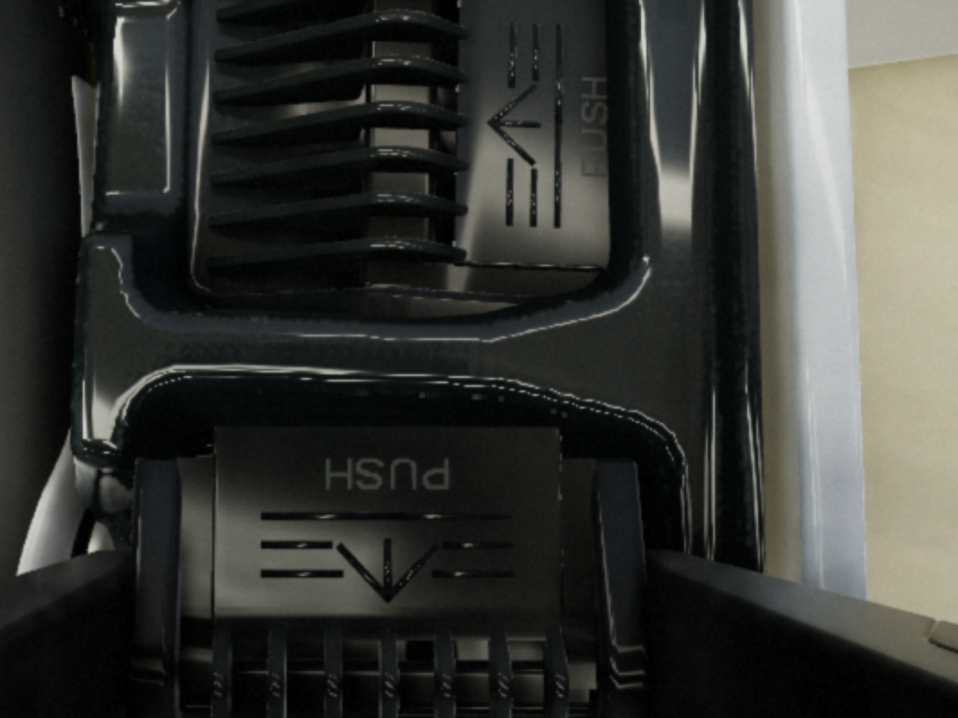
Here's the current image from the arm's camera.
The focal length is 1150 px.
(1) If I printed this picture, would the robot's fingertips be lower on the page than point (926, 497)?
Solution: Yes.
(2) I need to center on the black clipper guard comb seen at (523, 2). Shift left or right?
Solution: Right.
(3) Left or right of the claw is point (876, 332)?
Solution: Right.
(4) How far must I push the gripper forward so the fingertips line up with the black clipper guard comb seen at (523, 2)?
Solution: Approximately 0.029 m.
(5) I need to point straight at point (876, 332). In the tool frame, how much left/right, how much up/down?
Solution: 0.076 m to the right; 0.018 m up.
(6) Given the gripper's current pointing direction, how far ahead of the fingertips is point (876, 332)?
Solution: Approximately 0.062 m.
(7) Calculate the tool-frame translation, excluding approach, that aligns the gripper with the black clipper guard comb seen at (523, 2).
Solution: 0.017 m to the right; 0.060 m up.
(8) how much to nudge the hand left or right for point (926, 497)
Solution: 0.082 m to the right.
